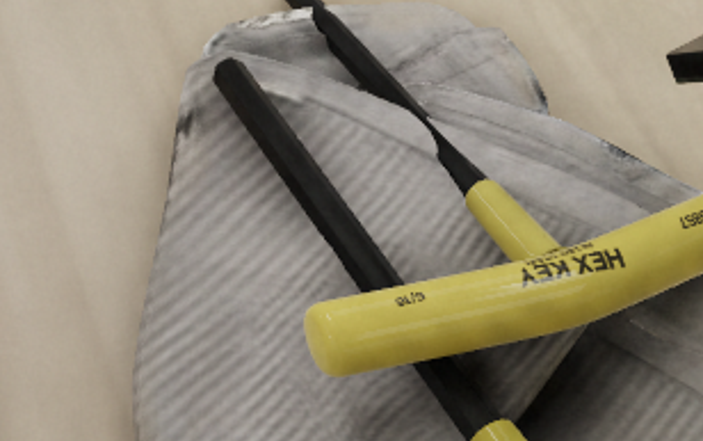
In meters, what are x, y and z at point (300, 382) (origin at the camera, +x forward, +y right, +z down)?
(0.384, -0.013, 0.040)

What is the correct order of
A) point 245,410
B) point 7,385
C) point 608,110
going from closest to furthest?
point 245,410 → point 7,385 → point 608,110

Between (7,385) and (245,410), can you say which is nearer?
(245,410)

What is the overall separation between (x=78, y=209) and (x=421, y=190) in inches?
4.51

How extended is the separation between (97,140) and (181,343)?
10.4 cm

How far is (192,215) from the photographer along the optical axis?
43.6 centimetres

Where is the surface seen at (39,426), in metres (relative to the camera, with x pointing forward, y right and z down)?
(0.422, -0.086, 0.057)

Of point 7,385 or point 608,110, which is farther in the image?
point 608,110

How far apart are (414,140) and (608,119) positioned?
7.1 centimetres

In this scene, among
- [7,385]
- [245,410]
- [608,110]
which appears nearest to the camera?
[245,410]

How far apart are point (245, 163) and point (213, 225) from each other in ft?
0.07

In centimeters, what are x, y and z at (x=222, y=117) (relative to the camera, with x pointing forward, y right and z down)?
(45.0, -3.8, -3.0)

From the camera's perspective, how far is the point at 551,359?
37.8 cm

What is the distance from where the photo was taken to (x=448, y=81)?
461 mm

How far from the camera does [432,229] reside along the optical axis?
40.5 centimetres

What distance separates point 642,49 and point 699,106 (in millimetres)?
29

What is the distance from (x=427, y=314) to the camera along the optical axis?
1.178 ft

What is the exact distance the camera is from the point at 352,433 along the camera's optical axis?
374 mm

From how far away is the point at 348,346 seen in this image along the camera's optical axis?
0.35 meters

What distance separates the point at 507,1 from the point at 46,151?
155 mm

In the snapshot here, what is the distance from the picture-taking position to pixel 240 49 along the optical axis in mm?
479

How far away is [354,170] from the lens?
1.387 feet
